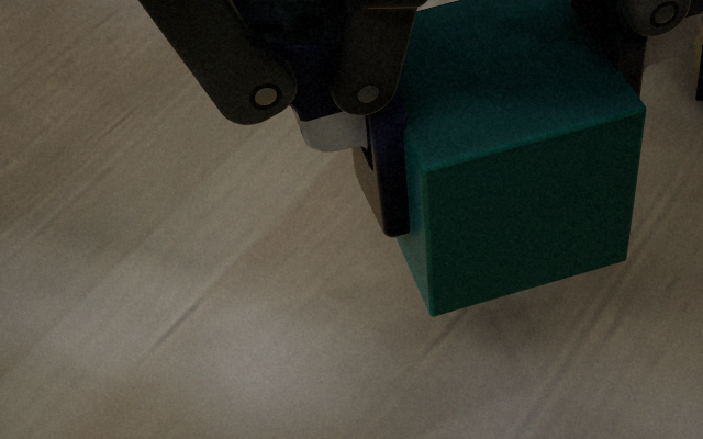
- pixel (168,4)-pixel (654,240) closer to camera: pixel (168,4)
- proximity winner pixel (169,328) vs pixel (125,156): pixel (169,328)
- measured distance pixel (208,127) to pixel (33,258) (m): 0.065
- camera range to pixel (33,258) (m): 0.322
- pixel (208,127) distance to camera (m): 0.352
- estimated 3D distance, pixel (169,328) to pixel (125,156) (m): 0.069
- pixel (695,145) range from camera (m): 0.326
